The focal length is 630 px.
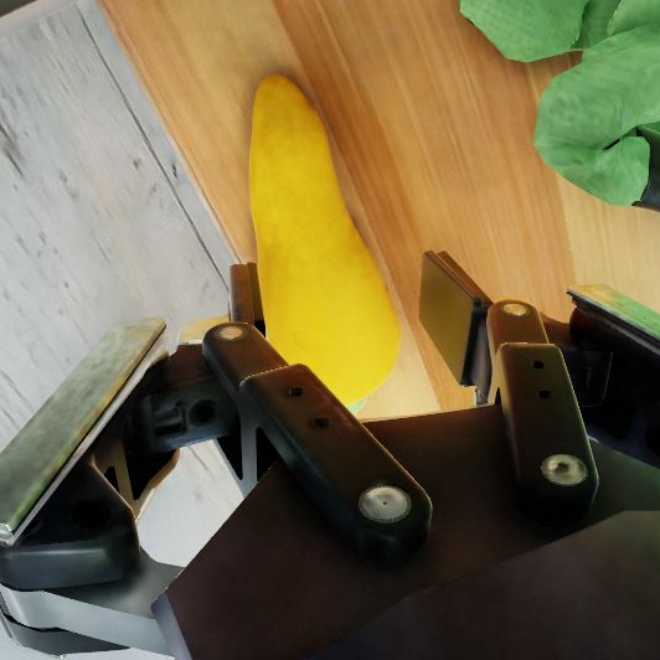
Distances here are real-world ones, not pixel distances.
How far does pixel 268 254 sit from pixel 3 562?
0.398 feet

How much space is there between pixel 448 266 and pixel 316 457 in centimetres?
8.7

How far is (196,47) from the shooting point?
0.17 meters

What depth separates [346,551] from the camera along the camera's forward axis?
0.08 m

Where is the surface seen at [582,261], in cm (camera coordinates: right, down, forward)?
(8.1, -1.9, 18.9)

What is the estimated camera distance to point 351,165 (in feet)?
0.60

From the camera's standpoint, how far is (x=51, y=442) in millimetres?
84

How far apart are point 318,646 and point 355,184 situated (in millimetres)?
146

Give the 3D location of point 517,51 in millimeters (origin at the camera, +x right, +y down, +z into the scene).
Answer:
(49, -66, 139)

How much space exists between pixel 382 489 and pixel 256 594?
21 mm

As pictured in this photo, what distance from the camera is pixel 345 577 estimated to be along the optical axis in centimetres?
7.4

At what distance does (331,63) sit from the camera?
0.16 meters

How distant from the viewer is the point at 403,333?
0.22 m

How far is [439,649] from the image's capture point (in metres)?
0.04

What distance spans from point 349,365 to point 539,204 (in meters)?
0.07

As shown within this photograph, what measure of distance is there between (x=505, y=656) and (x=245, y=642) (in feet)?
0.11

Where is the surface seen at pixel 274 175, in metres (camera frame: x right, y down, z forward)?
(-0.015, -0.042, 0.167)

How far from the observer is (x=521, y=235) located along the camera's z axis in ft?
0.61
